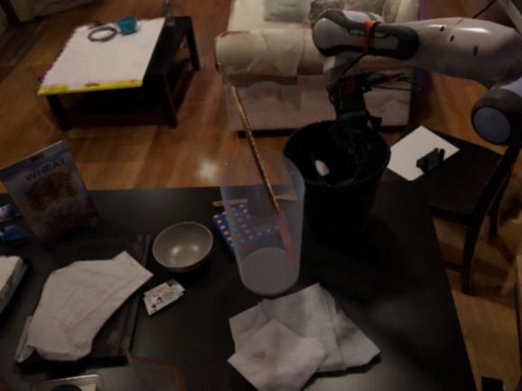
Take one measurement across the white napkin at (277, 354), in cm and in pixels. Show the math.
True span ≈ 16.0 cm
Edge pixels: (255, 333), (306, 381)
Apparent span = √((306 − 255)² + (381 − 333)²) = 70 px
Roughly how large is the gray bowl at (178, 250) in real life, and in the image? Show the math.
True span ≈ 16.3 cm
Edge pixels: (153, 247), (212, 247)
Apparent span = 212 − 153 = 59 px
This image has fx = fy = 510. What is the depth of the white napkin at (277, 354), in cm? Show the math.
Distance = focal length × true span / apparent span = 510 × 16.0 / 70 = 116.6 cm
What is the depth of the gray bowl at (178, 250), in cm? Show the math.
Distance = focal length × true span / apparent span = 510 × 16.3 / 59 = 140.9 cm
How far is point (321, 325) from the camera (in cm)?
122.0
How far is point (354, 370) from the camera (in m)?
1.146
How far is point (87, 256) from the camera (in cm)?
144.2
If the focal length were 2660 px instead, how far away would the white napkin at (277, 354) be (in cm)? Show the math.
Distance = focal length × true span / apparent span = 2660 × 16.0 / 70 = 608.0 cm
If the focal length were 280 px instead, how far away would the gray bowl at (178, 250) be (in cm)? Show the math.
Distance = focal length × true span / apparent span = 280 × 16.3 / 59 = 77.4 cm
